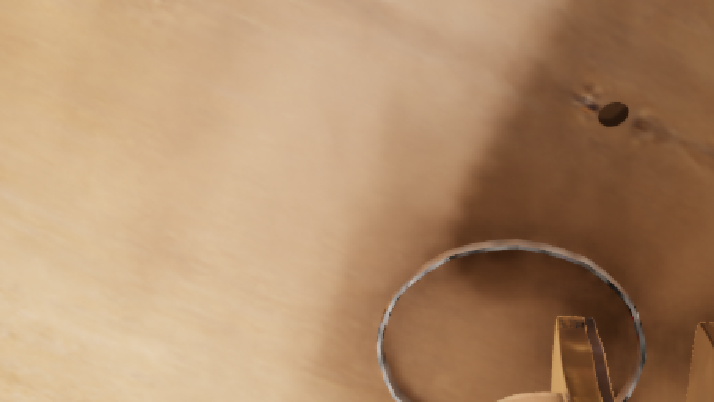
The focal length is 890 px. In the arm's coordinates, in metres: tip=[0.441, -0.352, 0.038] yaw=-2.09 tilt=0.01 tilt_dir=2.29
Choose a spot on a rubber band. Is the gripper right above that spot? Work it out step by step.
Rubber band: at (634, 371)
Where the gripper would land: (627, 341)
Error right in the image ≈ 0.002 m
Error up in the image ≈ -0.005 m
Image right, in the arm's axes = (cos(yaw), sin(yaw)) = (cos(-2.09), sin(-2.09)) = (-0.496, -0.868)
Image up, in the arm's axes = (-sin(yaw), cos(yaw)) = (0.868, -0.496)
Move = error right · image right + error up · image up = 0.002 · (-0.496, -0.868) + (-0.005) · (0.868, -0.496) = (-0.005, 0.001) m
Goal = tip + move = (0.441, -0.352) + (-0.005, 0.001) = (0.436, -0.351) m
Distance to move = √((-0.005)² + 0.001²) = 0.005 m
Lined up (within 0.02 m)? 0.005 < 0.02, so yes
